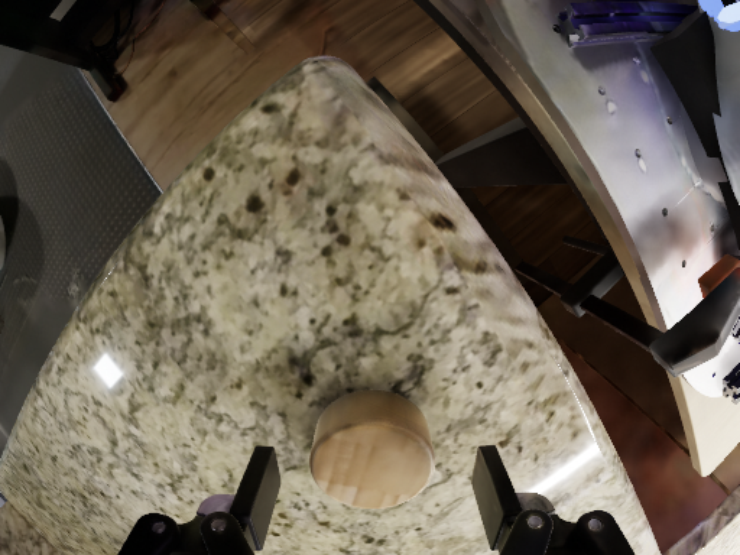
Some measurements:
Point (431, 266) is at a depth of one hundred thirty-two millimetres.
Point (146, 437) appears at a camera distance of one hundred fifty-two millimetres.
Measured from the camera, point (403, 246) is one hundred thirty millimetres away.
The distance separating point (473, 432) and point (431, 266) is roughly seventy-nine millimetres.
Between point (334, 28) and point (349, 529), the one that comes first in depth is point (349, 529).
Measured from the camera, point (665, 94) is one hundred forty-nine millimetres away.
